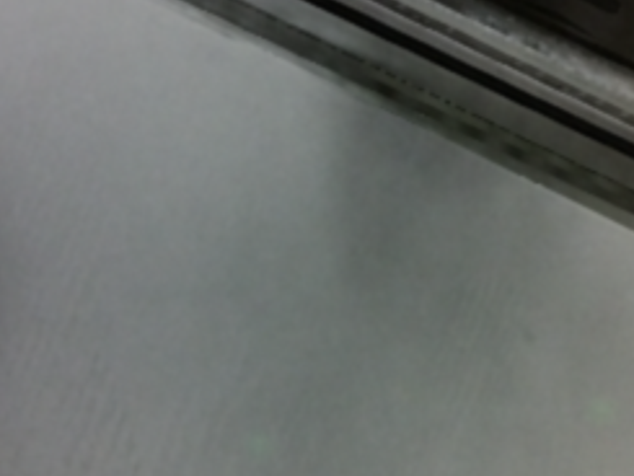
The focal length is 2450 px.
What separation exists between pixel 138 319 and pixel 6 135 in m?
0.068

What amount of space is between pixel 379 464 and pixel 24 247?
0.125 meters

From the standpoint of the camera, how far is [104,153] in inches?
29.51

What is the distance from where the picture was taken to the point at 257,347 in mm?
745

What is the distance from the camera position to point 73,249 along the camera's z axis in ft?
2.421

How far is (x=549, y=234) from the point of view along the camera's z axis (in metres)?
0.784

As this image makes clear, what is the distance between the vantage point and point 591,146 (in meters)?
0.818

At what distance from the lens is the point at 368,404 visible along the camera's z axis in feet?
2.460

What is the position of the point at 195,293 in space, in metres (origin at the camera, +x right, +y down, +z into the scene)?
(-0.037, 0.017, 0.745)

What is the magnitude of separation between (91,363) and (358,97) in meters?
0.125

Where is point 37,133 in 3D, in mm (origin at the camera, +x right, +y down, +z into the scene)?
(-84, -32, 746)

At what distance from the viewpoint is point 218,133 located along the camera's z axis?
0.762 m

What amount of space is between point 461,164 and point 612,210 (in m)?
0.062

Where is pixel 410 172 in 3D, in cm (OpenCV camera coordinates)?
(3.0, -2.1, 77.7)

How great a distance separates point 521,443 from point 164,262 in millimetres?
124

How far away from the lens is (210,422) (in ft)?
2.408

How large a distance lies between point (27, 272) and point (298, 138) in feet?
0.322

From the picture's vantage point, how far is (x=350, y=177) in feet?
2.528
